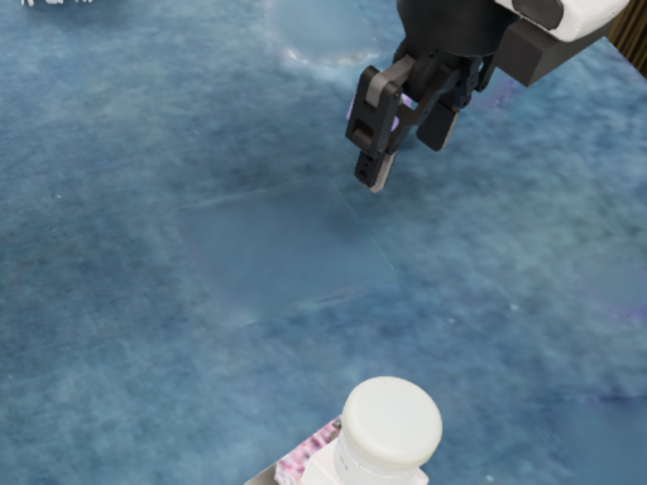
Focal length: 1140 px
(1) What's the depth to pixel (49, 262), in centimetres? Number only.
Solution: 79.0
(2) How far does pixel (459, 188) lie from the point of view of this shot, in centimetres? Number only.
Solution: 93.9
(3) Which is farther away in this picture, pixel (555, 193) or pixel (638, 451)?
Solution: pixel (555, 193)
